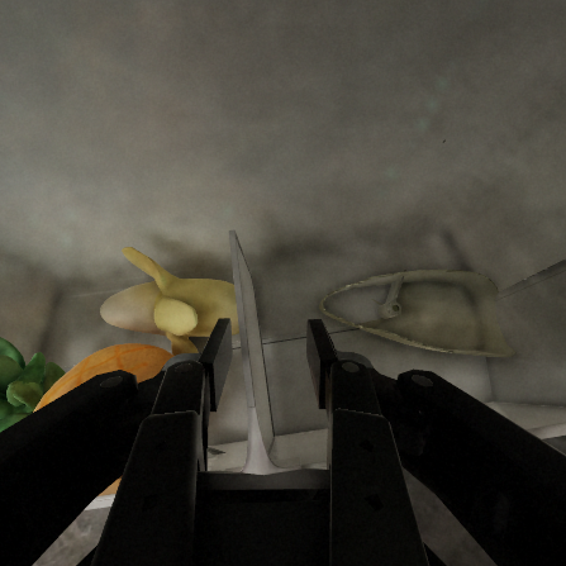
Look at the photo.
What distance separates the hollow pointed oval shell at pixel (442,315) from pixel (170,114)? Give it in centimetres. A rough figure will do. 26 centimetres
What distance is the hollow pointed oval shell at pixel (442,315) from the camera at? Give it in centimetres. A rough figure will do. 22 centimetres
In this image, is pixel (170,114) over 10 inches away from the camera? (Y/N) N
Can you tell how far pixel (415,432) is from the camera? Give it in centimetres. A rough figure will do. 7 centimetres
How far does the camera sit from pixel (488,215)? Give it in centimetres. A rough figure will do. 21 centimetres
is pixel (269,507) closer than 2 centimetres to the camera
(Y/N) N
